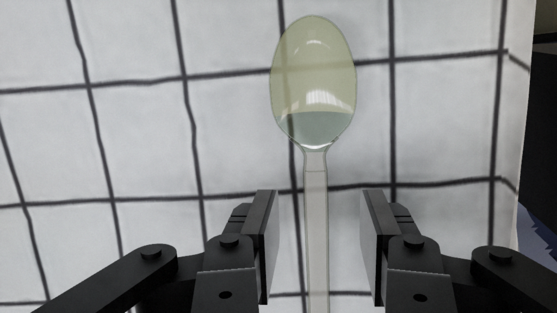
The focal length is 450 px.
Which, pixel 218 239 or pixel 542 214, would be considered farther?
pixel 542 214

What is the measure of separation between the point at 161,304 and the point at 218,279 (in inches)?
1.06

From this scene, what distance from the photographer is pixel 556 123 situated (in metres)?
0.36

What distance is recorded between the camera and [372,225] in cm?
12.7

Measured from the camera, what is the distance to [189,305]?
11.0 centimetres

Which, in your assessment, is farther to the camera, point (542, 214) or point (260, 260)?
point (542, 214)

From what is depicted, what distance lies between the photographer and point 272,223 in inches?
5.49

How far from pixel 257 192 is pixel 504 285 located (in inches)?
3.13

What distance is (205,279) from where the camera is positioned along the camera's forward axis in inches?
3.53

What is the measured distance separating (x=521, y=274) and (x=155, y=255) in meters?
0.08

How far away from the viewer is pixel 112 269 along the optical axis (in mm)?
104

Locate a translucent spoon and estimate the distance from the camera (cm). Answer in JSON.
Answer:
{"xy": [308, 94], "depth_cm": 16.3}

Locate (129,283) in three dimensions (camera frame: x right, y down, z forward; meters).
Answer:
(-0.032, 0.028, 0.098)

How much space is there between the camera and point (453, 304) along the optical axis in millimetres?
79

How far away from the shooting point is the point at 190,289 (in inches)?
4.29

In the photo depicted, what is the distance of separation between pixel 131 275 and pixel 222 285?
26 millimetres

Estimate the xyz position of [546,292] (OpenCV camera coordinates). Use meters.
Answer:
(0.054, 0.027, 0.090)

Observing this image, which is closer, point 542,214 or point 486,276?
point 486,276
